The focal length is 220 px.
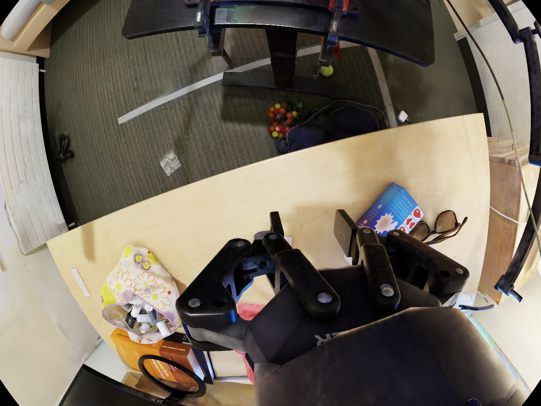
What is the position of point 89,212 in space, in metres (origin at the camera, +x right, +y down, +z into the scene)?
(-1.312, 0.072, 1.238)

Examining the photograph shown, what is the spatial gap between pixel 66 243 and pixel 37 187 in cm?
120.1

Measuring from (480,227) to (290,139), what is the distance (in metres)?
0.801

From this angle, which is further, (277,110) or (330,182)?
(277,110)

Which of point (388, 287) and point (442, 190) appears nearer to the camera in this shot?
point (388, 287)

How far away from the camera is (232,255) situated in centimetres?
10.7

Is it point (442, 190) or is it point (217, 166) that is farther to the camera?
point (217, 166)

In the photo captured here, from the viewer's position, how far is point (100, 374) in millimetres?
348

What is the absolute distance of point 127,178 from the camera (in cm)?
115.1

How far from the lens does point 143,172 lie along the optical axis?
1.136 m

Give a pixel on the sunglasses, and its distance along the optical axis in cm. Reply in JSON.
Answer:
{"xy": [448, 224], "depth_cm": 35.0}

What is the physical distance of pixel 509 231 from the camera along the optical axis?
43.2 cm

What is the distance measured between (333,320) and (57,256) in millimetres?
797

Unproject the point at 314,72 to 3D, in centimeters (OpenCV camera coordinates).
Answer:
(21.8, -64.5, 95.2)

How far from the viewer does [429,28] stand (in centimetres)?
24.5

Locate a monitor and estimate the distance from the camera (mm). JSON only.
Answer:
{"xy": [109, 388], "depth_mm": 322}

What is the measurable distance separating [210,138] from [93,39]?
4.149 feet

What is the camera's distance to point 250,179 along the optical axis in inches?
14.09

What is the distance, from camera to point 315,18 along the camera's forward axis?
267 millimetres
